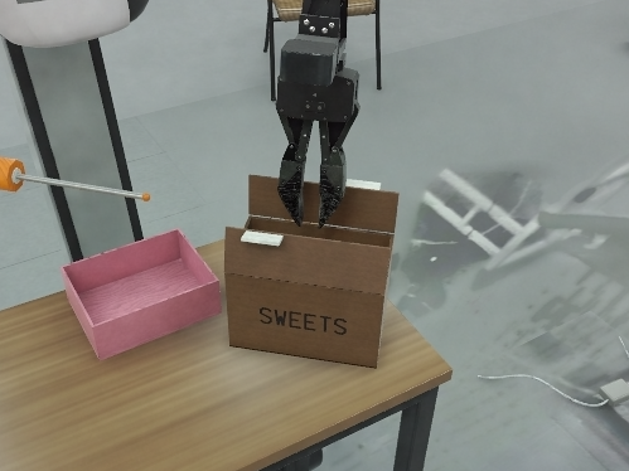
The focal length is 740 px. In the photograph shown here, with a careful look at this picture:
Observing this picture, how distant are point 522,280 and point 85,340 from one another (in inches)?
68.56

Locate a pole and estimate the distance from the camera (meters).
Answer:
[4,178], 0.703 meters

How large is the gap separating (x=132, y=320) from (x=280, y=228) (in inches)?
7.96

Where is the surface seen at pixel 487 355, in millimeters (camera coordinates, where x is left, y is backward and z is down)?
(-489, -2096, 341)

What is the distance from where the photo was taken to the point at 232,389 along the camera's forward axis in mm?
831

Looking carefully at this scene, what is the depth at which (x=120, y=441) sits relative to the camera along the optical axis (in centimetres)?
77.4

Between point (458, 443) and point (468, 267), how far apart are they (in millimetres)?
696

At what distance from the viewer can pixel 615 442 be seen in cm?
187.2

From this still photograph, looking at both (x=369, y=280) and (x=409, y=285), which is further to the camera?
(x=409, y=285)

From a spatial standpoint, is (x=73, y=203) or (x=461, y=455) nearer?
(x=73, y=203)

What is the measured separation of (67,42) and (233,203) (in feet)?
5.474

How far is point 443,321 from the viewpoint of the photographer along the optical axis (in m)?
2.200

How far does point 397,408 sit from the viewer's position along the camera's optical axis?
0.865 metres

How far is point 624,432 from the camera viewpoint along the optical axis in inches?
74.68

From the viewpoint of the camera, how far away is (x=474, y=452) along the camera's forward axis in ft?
6.036

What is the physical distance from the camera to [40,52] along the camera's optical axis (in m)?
1.193

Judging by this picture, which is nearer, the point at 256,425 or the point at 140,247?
the point at 256,425

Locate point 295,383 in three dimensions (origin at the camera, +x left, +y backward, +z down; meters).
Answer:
(0.021, -0.840, 0.168)

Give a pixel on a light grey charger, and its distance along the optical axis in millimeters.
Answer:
(611, 392), 1964 millimeters
